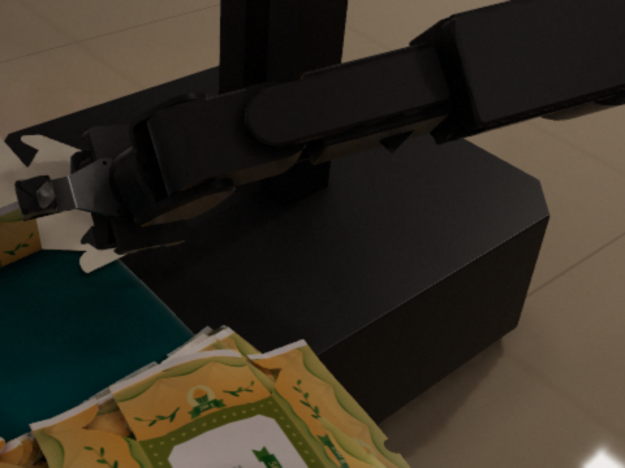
far object pixel (x=129, y=37) vs the flat yellow packaging near (x=280, y=425): pixel (x=129, y=37)
pixel (x=360, y=333) distance from lens: 3 ft
the flat yellow packaging near (x=280, y=425) to pixel (x=3, y=91) straight line: 5 ft
distance camera to pixel (x=620, y=363): 4 ft
farther from lens, pixel (x=387, y=232) or pixel (x=314, y=356): pixel (x=387, y=232)
